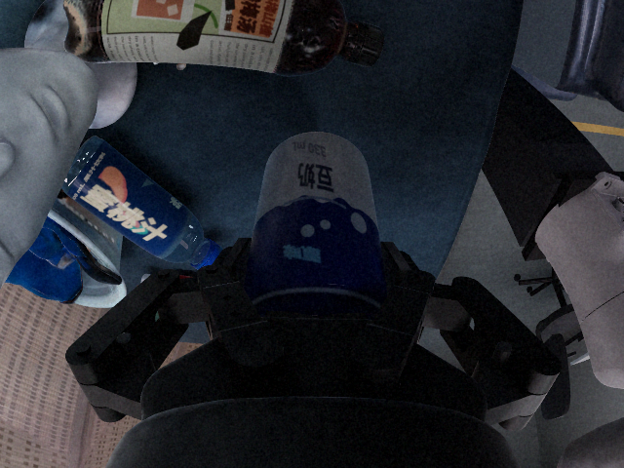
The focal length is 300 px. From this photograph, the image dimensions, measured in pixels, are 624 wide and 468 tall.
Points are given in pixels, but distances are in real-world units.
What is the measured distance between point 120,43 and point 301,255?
0.500 ft

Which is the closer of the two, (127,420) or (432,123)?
(432,123)

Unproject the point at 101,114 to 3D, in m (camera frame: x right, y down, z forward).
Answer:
(-0.194, -0.110, 0.218)

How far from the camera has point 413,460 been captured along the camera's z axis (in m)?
0.02

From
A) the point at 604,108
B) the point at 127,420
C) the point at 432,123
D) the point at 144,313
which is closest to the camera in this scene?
the point at 144,313

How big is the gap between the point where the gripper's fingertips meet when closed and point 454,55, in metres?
0.19

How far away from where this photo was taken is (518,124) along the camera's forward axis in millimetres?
359

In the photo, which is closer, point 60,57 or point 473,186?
point 60,57

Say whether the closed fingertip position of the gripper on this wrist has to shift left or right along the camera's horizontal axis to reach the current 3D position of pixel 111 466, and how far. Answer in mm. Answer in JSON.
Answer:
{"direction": "left", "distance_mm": 27}

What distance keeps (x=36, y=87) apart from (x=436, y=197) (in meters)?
0.35

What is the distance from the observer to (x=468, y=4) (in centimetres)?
15.8

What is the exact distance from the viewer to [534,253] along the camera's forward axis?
372 mm

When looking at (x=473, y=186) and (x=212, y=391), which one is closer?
(x=212, y=391)

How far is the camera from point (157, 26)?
11.8 centimetres

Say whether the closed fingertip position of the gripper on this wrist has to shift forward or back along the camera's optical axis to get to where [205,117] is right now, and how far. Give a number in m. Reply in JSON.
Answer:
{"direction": "forward", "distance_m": 0.089}

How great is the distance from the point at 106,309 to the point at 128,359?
2.408 feet

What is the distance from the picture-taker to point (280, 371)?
0.06 meters

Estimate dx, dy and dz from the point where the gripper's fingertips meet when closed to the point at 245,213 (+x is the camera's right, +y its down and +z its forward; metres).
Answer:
(-0.079, -0.036, 0.187)

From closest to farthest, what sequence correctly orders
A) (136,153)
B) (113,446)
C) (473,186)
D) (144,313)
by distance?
(144,313), (136,153), (473,186), (113,446)

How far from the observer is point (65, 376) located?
463mm

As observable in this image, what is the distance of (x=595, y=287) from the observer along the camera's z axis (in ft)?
0.77

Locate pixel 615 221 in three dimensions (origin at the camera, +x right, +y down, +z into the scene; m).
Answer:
(0.355, -0.014, 0.227)

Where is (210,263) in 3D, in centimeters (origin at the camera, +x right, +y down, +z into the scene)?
(-11.9, 3.5, 33.9)

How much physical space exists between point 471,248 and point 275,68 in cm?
181.6

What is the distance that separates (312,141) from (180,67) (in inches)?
5.51

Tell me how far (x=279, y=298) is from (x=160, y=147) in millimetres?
239

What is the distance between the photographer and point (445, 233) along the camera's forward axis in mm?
366
